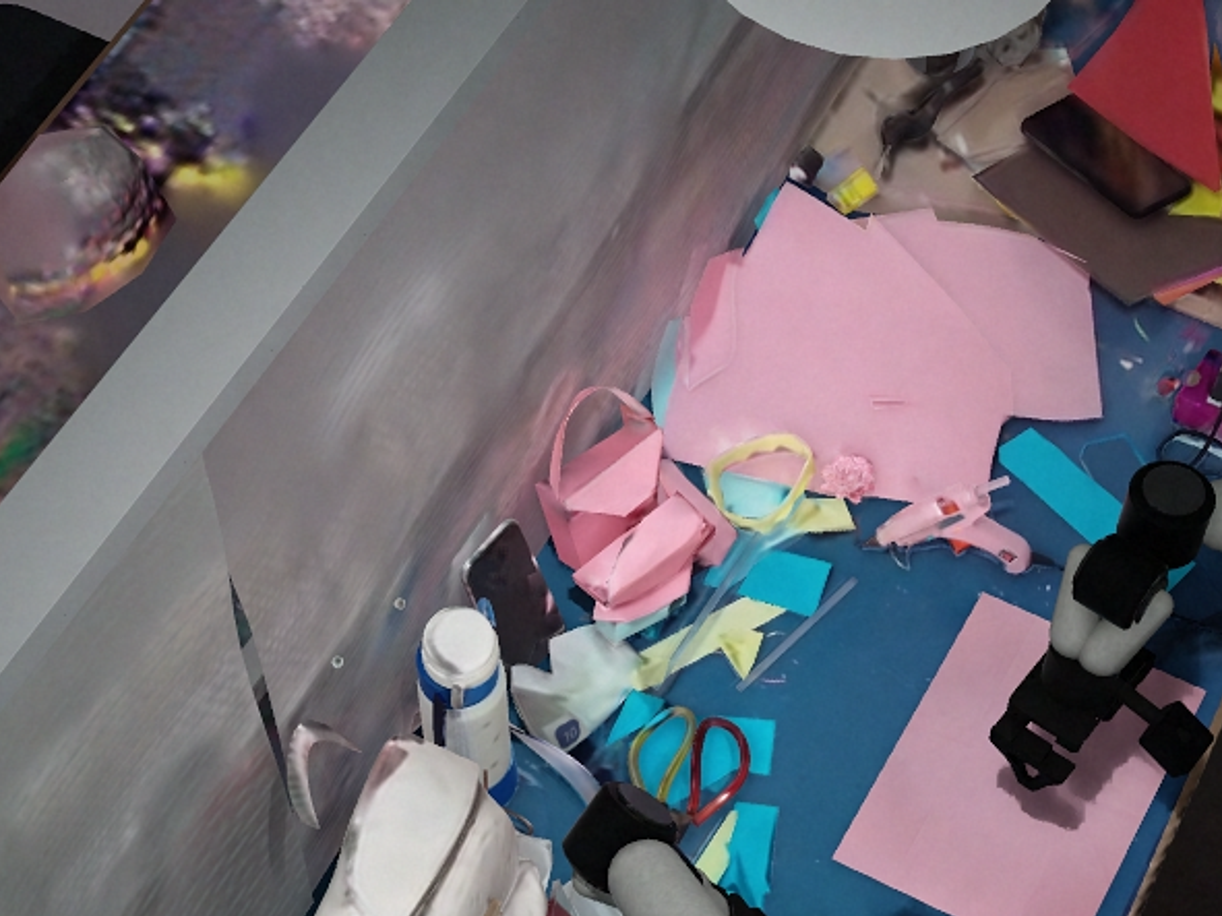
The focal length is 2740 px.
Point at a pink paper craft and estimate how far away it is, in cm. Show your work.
Position in the image: (648, 567)
Edges: (593, 612), (705, 523)
Span in the image = √((705 − 593)² + (612 − 523)²) = 143 px
Actual span ≈ 12.0 cm
Distance from the camera = focal length × actual span ÷ span in the image = 2740 × 12.0 ÷ 143 = 229.9 cm
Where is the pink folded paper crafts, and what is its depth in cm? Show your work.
Position in the image: (598, 484)
Edges: (568, 564), (636, 399)
Span in the image = √((636 − 568)² + (564 − 399)²) = 178 px
Actual span ≈ 16.0 cm
Distance from the camera = focal length × actual span ÷ span in the image = 2740 × 16.0 ÷ 178 = 246.3 cm
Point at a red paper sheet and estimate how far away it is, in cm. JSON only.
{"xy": [1183, 127], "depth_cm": 267.8}
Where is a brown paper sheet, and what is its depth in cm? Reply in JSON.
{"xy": [1136, 269], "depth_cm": 257.8}
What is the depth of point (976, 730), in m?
2.305
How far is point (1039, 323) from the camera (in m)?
2.539
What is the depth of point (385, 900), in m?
1.925
